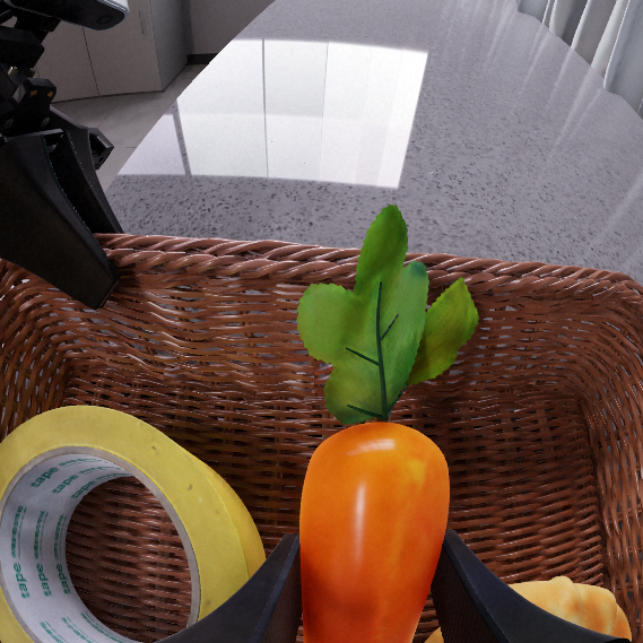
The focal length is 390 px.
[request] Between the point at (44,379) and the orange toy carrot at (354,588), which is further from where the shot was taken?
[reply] The point at (44,379).
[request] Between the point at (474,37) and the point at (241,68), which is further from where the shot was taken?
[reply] The point at (474,37).
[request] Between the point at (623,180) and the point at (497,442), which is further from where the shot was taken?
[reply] The point at (623,180).
